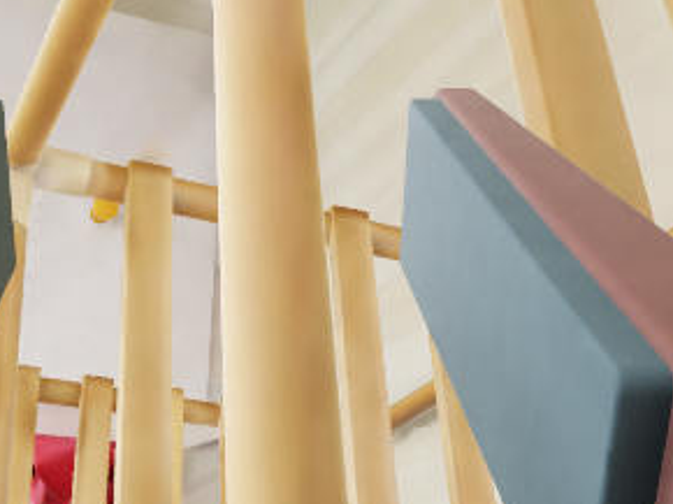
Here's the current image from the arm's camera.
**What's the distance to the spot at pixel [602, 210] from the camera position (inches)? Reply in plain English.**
2.9 inches or so.

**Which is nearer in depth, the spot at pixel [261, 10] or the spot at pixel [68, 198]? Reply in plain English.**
That's the spot at pixel [261, 10].

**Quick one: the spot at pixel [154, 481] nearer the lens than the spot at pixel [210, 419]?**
yes

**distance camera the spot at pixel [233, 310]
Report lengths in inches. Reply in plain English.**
Roughly 6.0 inches.

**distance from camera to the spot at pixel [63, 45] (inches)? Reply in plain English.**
Somewhere near 13.8 inches.

